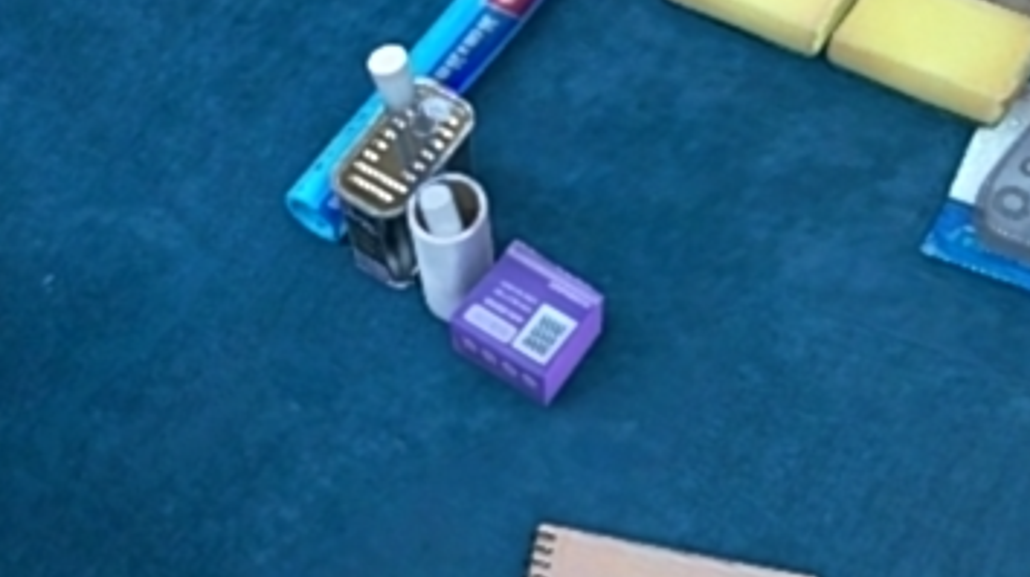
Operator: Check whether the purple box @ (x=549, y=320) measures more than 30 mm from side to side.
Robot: Yep
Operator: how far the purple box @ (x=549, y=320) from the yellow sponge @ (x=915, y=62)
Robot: Roughly 294 mm.
